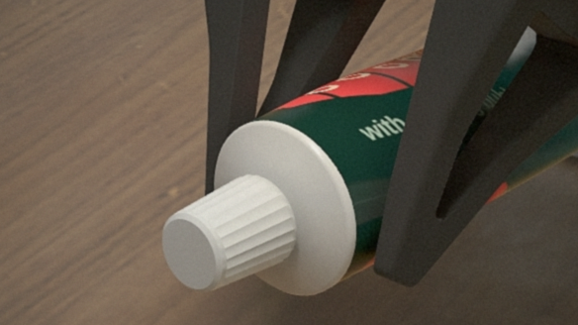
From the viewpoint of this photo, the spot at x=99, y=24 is 61 cm away.
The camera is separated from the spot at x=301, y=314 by 45 cm.
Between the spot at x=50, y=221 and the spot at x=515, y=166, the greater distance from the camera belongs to the spot at x=50, y=221.
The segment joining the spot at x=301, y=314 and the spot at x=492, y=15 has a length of 15 cm.
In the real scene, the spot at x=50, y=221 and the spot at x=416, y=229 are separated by 18 cm, point to point.
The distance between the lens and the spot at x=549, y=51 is 37 cm.
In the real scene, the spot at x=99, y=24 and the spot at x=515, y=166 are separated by 27 cm, point to point.
